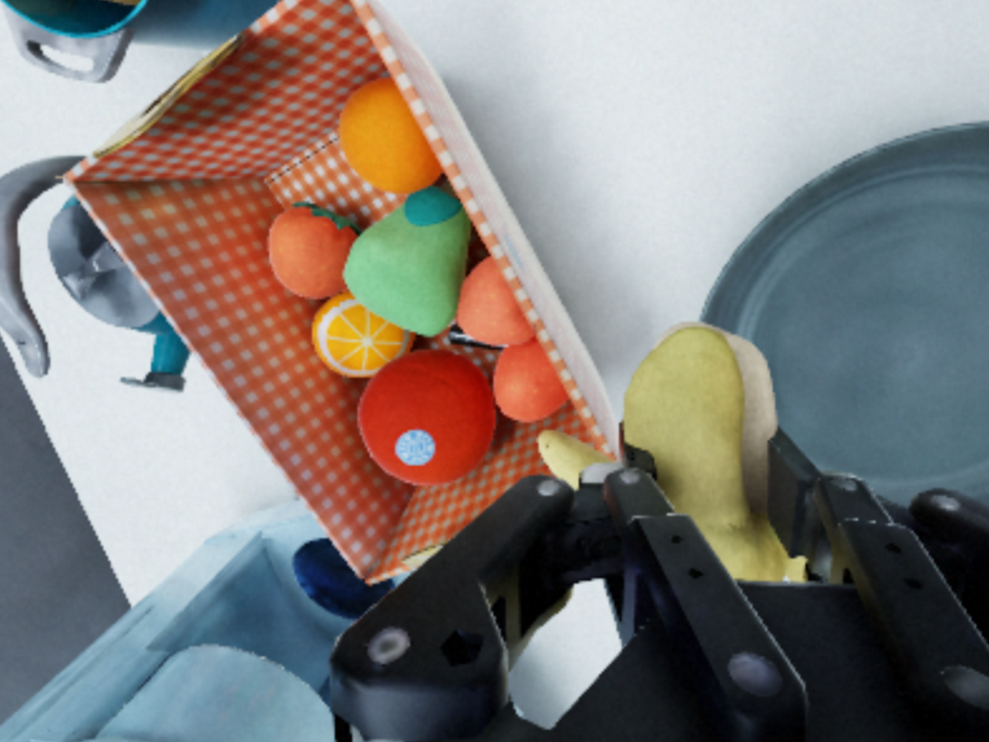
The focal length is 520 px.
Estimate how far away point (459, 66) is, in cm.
29.1
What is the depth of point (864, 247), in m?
0.285
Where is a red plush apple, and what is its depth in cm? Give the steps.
Location: (451, 406)
Edge pixels: (357, 417), (495, 417)
Size in the image = 495 − 357 = 138 px
True size ≈ 7.7 cm
Distance = focal length × true size ÷ size in the image = 520 × 7.7 ÷ 138 = 29.0 cm
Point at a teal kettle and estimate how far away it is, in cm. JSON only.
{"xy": [1, 270], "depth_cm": 24.0}
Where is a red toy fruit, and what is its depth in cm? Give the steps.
Location: (325, 247)
Edge pixels: (298, 293), (321, 208)
Size in the image = √((321 − 298)² + (293 − 208)²) = 88 px
True size ≈ 5.0 cm
Distance = focal length × true size ÷ size in the image = 520 × 5.0 ÷ 88 = 29.5 cm
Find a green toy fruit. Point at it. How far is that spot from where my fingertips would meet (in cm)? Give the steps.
Where the fingertips would meet: pixel (696, 451), depth ≈ 16.5 cm
Green toy fruit: pixel (419, 242), depth ≈ 27.5 cm
Forward = object depth − fingertip depth = 27.5 − 16.5 = 11.0 cm
Right of the fingertips ≈ -11.9 cm
Down from the fingertips ≈ -8.3 cm
Straight-line distance = √(forward² + right² + down²) = √(11.0² + (-11.9)² + (-8.3)²) = 18.2 cm
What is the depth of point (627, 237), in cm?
31.1
